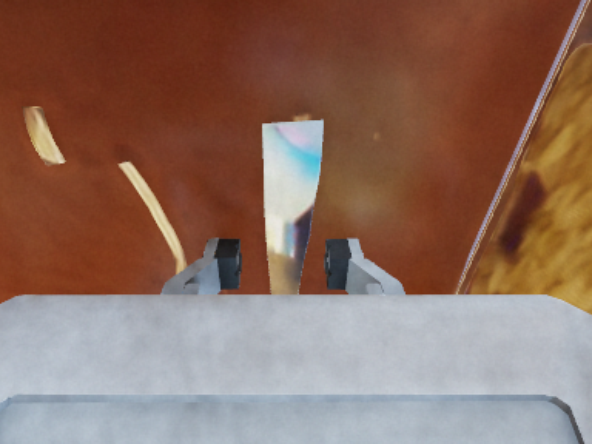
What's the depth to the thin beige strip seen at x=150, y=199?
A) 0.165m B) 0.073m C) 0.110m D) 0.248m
A
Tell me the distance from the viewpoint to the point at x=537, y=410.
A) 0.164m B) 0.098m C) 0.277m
B
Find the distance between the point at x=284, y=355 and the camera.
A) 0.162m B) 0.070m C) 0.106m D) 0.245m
C
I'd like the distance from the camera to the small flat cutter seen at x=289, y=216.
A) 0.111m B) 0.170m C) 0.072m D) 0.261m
B
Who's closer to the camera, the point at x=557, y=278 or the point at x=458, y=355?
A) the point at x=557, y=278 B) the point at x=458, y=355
B
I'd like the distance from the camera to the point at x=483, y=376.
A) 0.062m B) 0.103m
B
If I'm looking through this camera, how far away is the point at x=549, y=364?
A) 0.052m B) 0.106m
B
